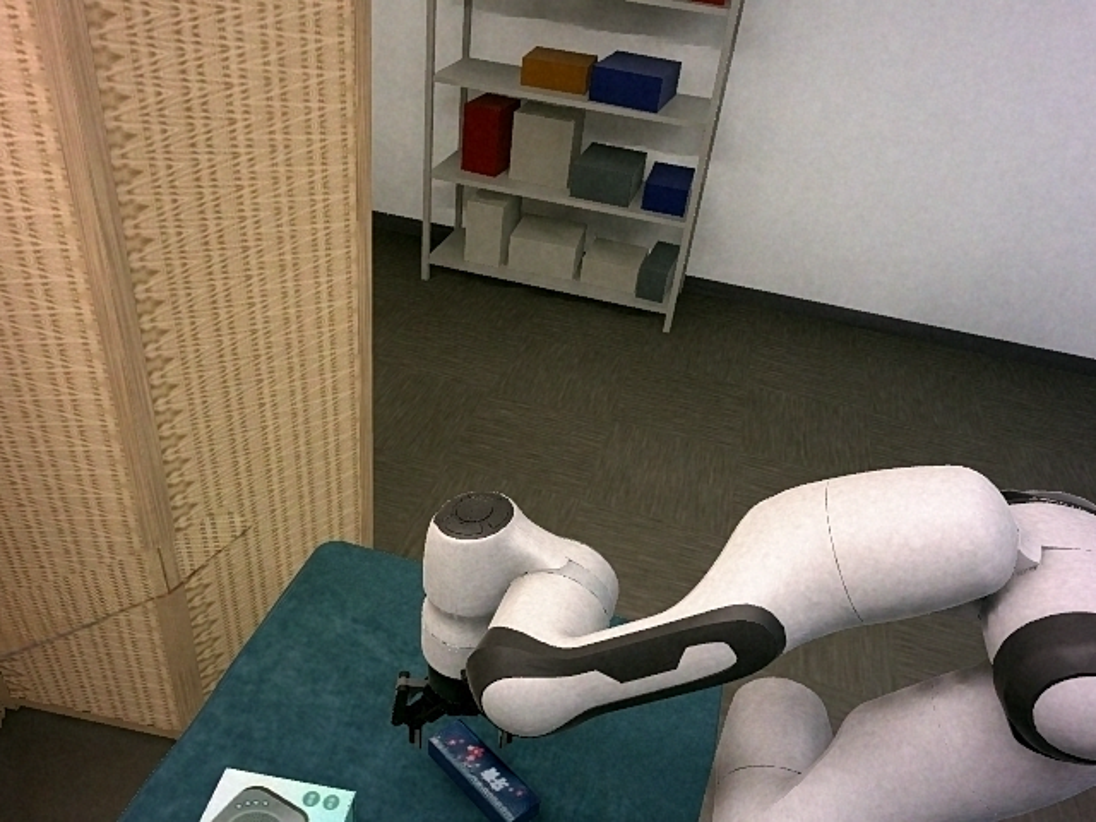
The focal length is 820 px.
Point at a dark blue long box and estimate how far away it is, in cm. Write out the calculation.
Position in the image: (471, 761)
Endpoints: (465, 794), (499, 759)
Size in the image = √((499 - 465)² + (794 - 759)²) = 49 px
Physical size ≈ 6.2 cm
Depth = focal length × physical size / size in the image = 820 × 6.2 / 49 = 103.8 cm
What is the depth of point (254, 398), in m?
1.58
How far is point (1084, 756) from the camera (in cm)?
51.0
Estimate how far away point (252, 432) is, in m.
1.62
